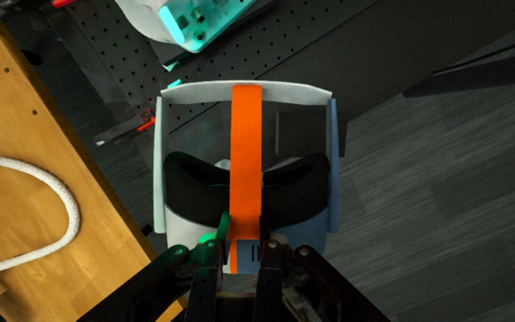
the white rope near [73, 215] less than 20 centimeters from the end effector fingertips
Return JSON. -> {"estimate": false}
